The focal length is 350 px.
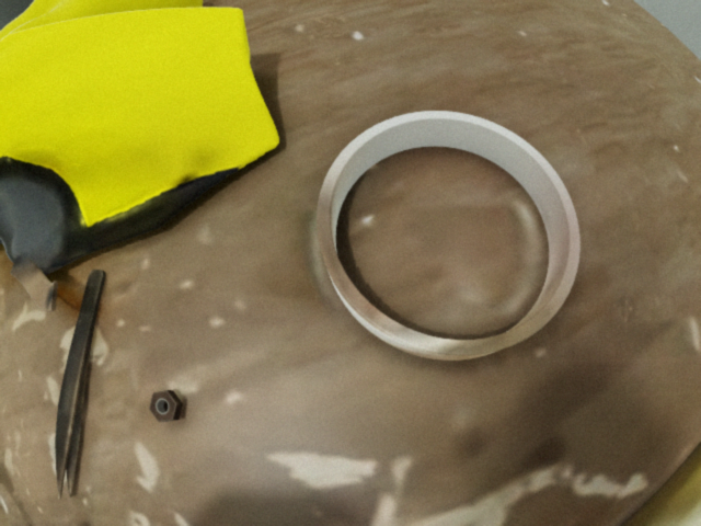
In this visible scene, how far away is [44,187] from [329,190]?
0.14 metres

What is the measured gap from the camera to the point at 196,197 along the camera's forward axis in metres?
0.14

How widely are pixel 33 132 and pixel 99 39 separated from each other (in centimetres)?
5.5

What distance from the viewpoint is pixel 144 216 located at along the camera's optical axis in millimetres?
130

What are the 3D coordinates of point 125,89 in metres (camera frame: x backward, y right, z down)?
(-0.123, -0.102, -0.079)

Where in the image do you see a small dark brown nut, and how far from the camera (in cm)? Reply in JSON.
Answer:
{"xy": [160, 414], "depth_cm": 10.5}

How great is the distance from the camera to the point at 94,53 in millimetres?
117

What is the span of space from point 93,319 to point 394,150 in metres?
0.15

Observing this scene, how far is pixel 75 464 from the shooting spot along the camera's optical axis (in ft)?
0.33

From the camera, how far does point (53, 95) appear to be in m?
0.11

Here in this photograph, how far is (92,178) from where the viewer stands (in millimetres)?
124

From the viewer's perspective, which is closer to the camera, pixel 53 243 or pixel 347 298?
pixel 347 298

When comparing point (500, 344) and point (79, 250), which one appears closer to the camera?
point (500, 344)

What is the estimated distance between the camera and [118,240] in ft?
0.43

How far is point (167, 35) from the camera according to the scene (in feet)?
0.41

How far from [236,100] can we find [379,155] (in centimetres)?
6.7

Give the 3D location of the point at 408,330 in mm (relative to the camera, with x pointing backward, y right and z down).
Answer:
(-98, 16, 19)

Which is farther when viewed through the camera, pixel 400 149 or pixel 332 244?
pixel 400 149
